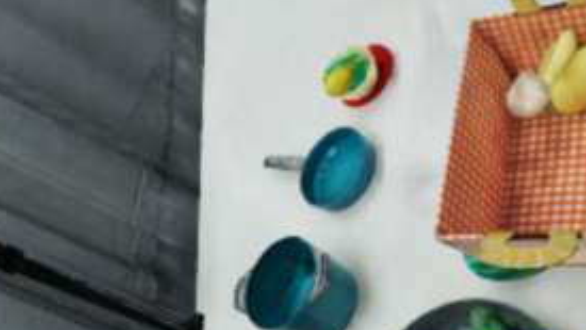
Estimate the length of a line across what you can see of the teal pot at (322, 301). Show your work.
True size ≈ 13.4 cm
Opposite edges: (254, 267), (349, 324)
Size in the image = sqrt((349 - 254)^2 + (324 - 267)^2) = 111 px
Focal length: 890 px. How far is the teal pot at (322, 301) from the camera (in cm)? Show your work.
Distance from the camera = focal length * true size / size in the image = 890 * 13.4 / 111 = 107.4 cm
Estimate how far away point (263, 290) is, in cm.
107.9
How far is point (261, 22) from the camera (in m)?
1.529
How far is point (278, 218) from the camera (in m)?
1.224
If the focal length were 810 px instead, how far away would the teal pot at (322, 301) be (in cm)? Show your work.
Distance from the camera = focal length * true size / size in the image = 810 * 13.4 / 111 = 97.8 cm
